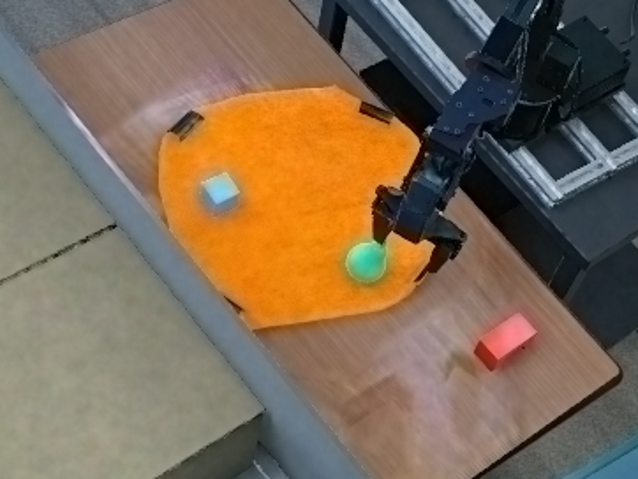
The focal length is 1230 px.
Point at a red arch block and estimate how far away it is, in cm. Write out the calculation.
Position in the image: (497, 351)
Edges: (479, 360), (530, 324)
Apparent size = √((530 - 479)² + (360 - 324)²) = 62 px
Physical size ≈ 6.5 cm
Depth = focal length × physical size / apparent size = 1230 × 6.5 / 62 = 129.0 cm
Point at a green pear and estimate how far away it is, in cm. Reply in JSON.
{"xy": [365, 257], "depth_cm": 126.7}
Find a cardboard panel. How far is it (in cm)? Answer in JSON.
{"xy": [300, 439], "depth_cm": 112.9}
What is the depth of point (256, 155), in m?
1.34
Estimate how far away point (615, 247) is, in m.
1.47
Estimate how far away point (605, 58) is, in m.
1.49
